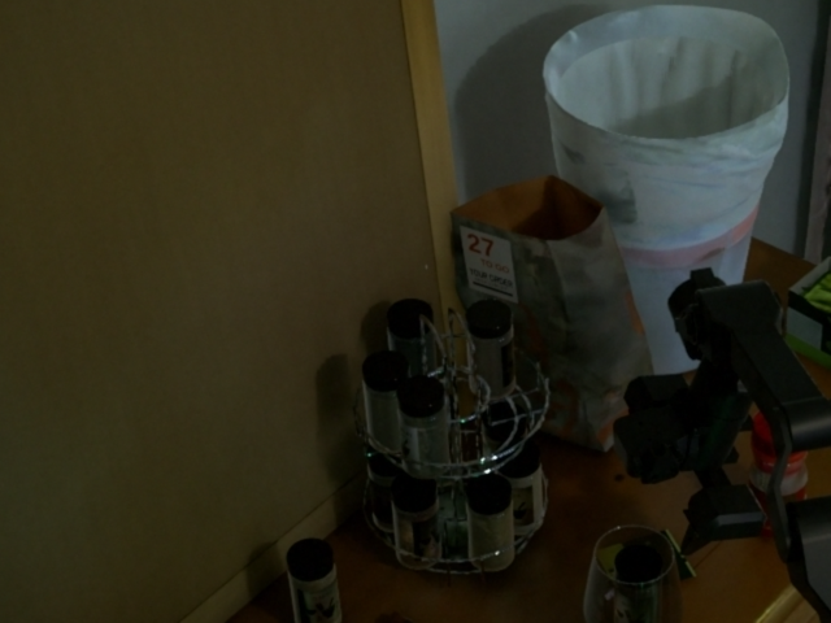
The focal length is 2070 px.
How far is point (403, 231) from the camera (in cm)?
193.1
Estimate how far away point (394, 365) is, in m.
1.842
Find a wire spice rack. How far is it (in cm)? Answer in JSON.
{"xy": [451, 493], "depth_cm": 202.8}
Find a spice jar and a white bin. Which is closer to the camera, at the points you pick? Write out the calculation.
Spice jar: at (435, 448), depth ~ 183.4 cm
White bin: at (709, 133), depth ~ 213.1 cm
Compare the depths: 183.4 < 213.1
Closer: spice jar
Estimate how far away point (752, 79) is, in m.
2.053
